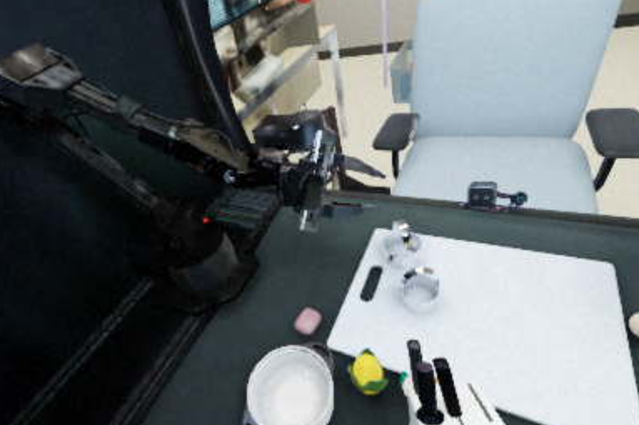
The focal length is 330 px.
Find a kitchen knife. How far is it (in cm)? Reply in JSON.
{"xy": [446, 389], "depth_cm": 29.5}
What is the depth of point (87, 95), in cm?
43.7
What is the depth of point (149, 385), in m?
0.524
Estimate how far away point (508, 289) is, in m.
0.506
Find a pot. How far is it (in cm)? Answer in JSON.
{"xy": [287, 397], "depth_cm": 47.2}
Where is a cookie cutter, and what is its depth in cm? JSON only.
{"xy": [401, 264], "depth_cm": 56.9}
